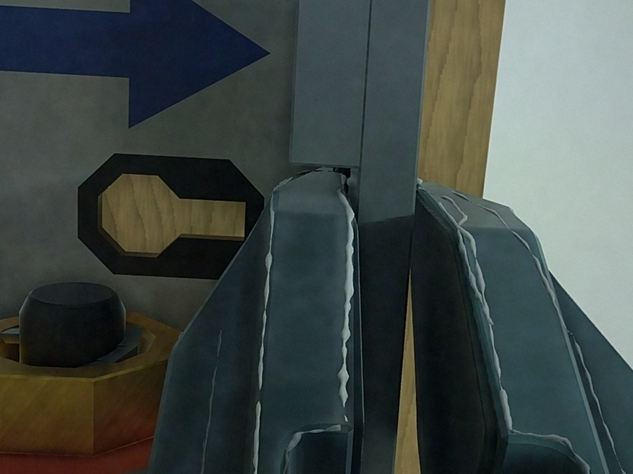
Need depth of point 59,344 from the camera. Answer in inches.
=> around 4.4 in
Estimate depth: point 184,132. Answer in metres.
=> around 0.143 m
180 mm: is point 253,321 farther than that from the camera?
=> nope
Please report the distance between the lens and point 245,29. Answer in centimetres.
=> around 13.9 cm
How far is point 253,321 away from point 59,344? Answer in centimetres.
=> around 4.3 cm
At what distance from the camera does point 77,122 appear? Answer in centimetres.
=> around 14.2 cm
